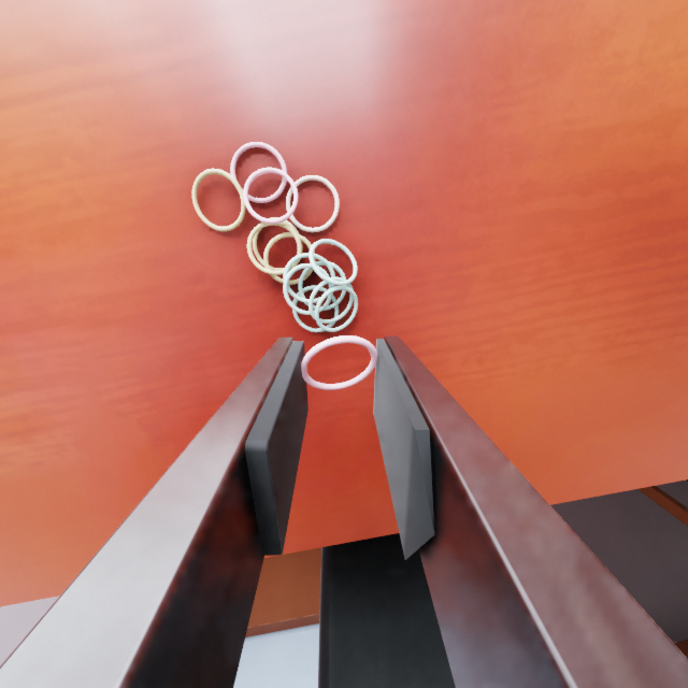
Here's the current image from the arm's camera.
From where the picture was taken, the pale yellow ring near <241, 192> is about 98 mm away.
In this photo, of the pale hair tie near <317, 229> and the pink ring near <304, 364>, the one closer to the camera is the pink ring.
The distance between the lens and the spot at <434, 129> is 98 mm.
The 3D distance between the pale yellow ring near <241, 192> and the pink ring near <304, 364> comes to 75 mm.
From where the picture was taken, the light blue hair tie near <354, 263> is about 107 mm away.
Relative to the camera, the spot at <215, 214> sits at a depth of 103 mm.
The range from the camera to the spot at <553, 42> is 92 mm.
